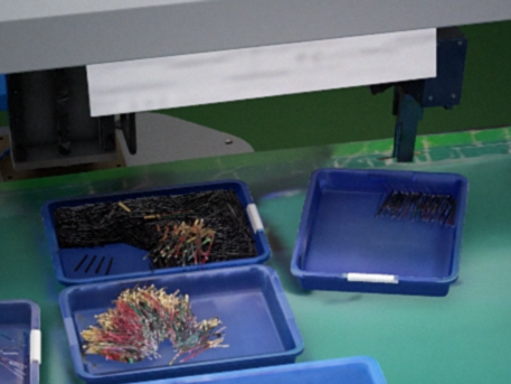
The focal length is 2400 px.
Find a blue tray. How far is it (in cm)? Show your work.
Pixel: (352, 256)
Edge pixels: (298, 227), (462, 235)
Size in the image = sqrt((462 - 298)^2 + (235 - 227)^2) = 164 px
True size: about 16.9 cm
Depth = focal length * true size / size in the image = 2400 * 16.9 / 164 = 247.3 cm
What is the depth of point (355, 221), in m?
2.521
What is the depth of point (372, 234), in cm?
249.8
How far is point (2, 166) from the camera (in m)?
3.278
